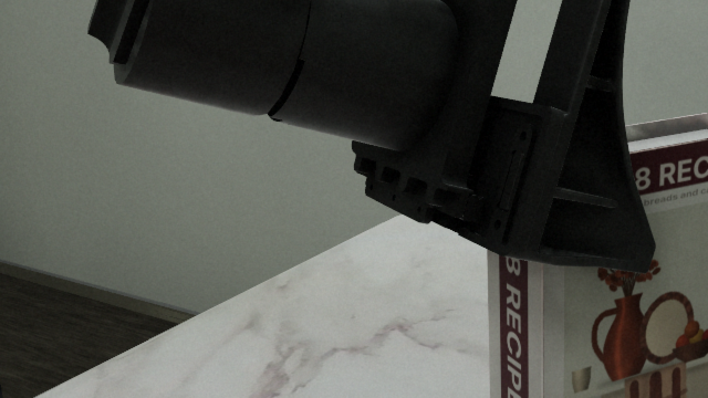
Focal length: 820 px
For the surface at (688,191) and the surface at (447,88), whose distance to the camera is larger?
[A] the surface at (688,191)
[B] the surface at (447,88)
[A]
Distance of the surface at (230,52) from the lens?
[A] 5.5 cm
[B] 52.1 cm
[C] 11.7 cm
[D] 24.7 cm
[D]
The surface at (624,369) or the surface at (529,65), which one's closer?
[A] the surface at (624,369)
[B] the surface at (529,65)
[A]
